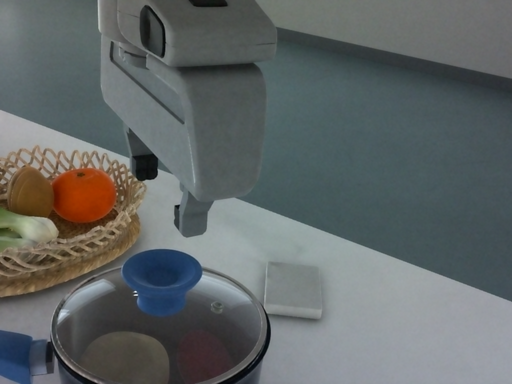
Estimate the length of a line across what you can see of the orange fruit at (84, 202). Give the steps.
Physical size ≈ 6.7 cm
Opposite edges: (82, 168), (86, 222)
Apparent size = √((86 − 82)² + (222 − 168)²) = 54 px
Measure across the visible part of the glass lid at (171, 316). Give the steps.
Physical size ≈ 16.6 cm
Opposite edges: (52, 316), (265, 316)
Apparent size = 265 − 52 = 213 px
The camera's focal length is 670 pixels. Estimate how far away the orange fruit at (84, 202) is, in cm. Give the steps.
Depth = focal length × physical size ÷ apparent size = 670 × 6.7 ÷ 54 = 83.1 cm
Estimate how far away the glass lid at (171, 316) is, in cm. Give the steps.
Depth = focal length × physical size ÷ apparent size = 670 × 16.6 ÷ 213 = 52.2 cm
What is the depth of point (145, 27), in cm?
36.7
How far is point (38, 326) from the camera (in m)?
0.649
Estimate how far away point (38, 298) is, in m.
0.690
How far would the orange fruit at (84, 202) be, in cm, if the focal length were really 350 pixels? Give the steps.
Depth = focal length × physical size ÷ apparent size = 350 × 6.7 ÷ 54 = 43.4 cm
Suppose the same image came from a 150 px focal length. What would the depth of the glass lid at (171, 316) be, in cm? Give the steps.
Depth = focal length × physical size ÷ apparent size = 150 × 16.6 ÷ 213 = 11.7 cm
